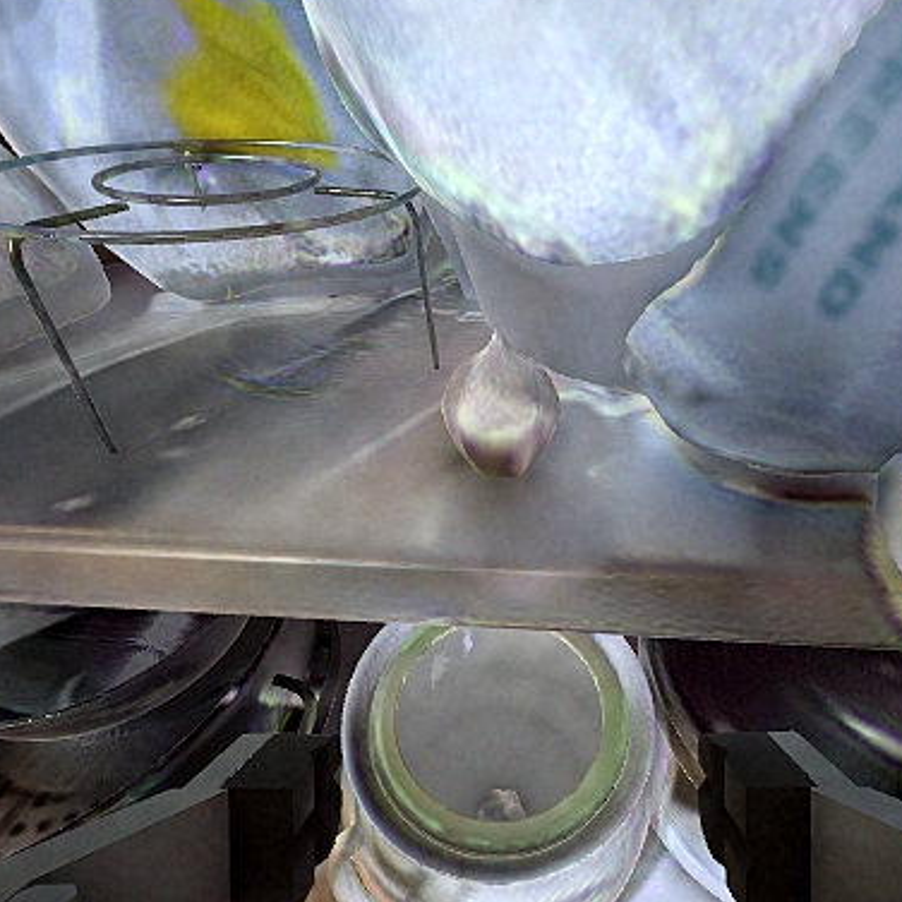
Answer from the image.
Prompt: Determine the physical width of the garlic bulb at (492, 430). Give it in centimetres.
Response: In reality, the garlic bulb at (492, 430) is 4.1cm wide.

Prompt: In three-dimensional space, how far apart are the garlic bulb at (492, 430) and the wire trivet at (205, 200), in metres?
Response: The wire trivet at (205, 200) lies at a distance from the garlic bulb at (492, 430) of about 0.120m.

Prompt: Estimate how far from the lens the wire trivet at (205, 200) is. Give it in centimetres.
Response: From where the picture was taken, the wire trivet at (205, 200) is about 16.0cm away.

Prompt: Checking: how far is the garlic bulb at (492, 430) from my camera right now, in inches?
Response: The distance from the camera to the garlic bulb at (492, 430) is 5.9in.

